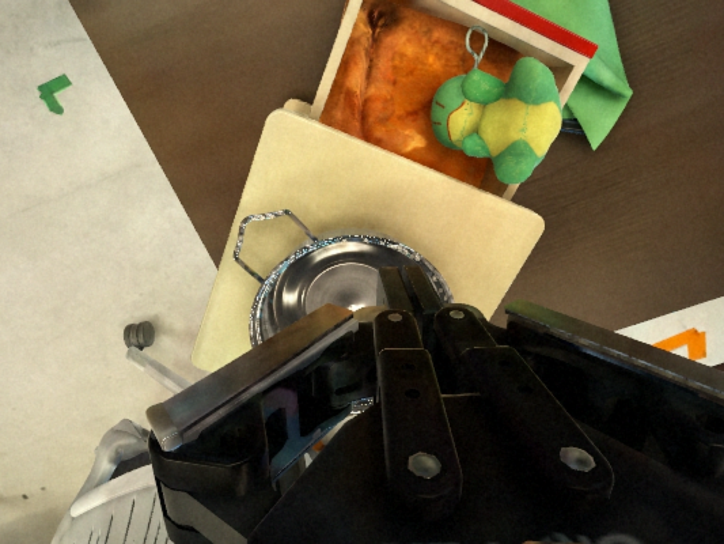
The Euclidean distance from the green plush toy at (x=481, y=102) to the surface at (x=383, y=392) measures 16.6 cm.
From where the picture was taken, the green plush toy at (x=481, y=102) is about 21.3 cm away.
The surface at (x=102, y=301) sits 111.6 cm from the camera.
